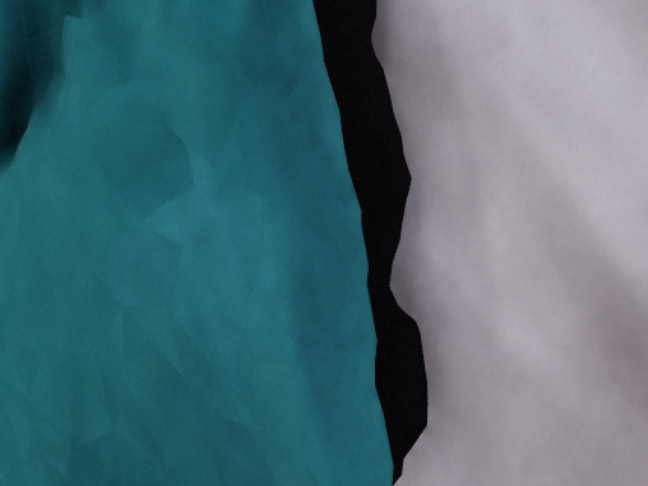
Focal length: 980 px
camera-to-spot at (x=282, y=264) distance: 12.3 cm
the spot at (x=26, y=93)–the spot at (x=7, y=249) distance: 2.5 cm
the spot at (x=7, y=249) z-depth: 15.7 cm
nearest to cam (the spot at (x=521, y=352)|the spot at (x=45, y=199)): the spot at (x=45, y=199)
the spot at (x=26, y=93) z-depth: 15.9 cm
the spot at (x=489, y=253) → the spot at (x=217, y=328) length: 10.2 cm
nearer item, the spot at (x=217, y=328) vs the spot at (x=489, y=253): the spot at (x=217, y=328)
